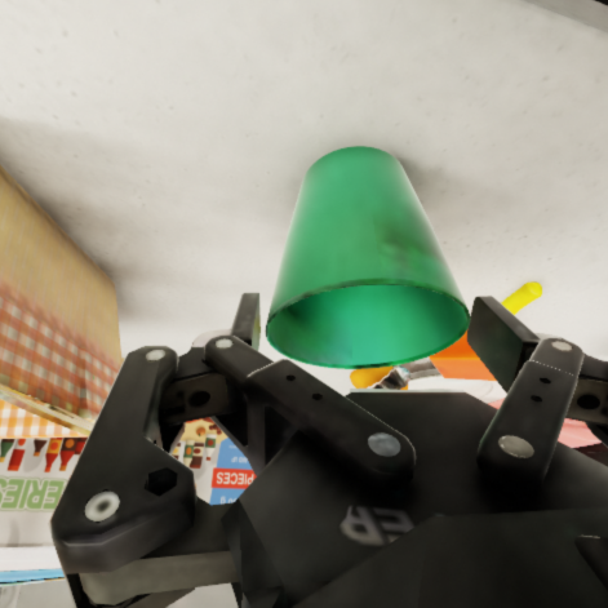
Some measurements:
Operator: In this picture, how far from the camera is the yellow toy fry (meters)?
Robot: About 0.281 metres from the camera.
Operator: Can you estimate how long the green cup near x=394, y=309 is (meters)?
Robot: Estimated 0.096 metres.
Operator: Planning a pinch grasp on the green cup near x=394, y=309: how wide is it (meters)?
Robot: Around 0.067 metres across.
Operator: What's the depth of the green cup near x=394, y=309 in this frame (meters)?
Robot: About 0.196 metres from the camera.
